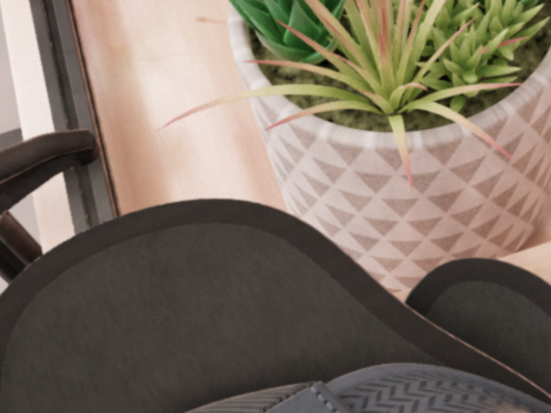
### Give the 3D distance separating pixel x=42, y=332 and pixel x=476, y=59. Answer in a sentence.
The distance separating pixel x=42, y=332 and pixel x=476, y=59 is roughly 6.5 inches.

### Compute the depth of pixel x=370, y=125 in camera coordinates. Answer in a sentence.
The distance between the lens and pixel x=370, y=125 is 12.8 inches.

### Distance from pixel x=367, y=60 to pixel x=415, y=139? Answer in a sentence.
The real-world distance between pixel x=415, y=139 and pixel x=367, y=60 is approximately 1.2 inches.

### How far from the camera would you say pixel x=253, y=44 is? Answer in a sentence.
The distance between the camera and pixel x=253, y=44 comes out to 13.8 inches.

